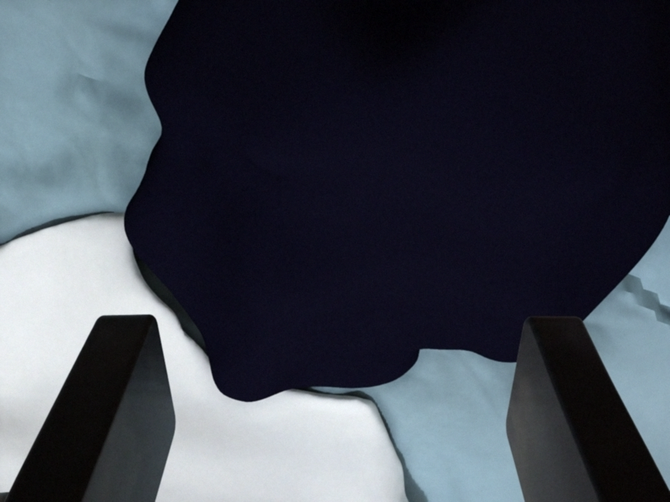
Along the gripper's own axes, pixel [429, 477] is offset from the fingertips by 6.4 cm to the right, 29.9 cm down and 22.7 cm forward.
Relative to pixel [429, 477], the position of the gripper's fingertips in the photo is higher.
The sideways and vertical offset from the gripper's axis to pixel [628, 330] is 16.7 cm to the right and 17.0 cm down.
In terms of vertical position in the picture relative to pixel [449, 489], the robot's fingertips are further up.
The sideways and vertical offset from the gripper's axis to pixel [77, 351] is 14.7 cm to the left and 18.0 cm down.
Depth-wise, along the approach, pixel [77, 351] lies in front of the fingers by 21.6 cm.
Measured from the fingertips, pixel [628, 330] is 32.7 cm away.
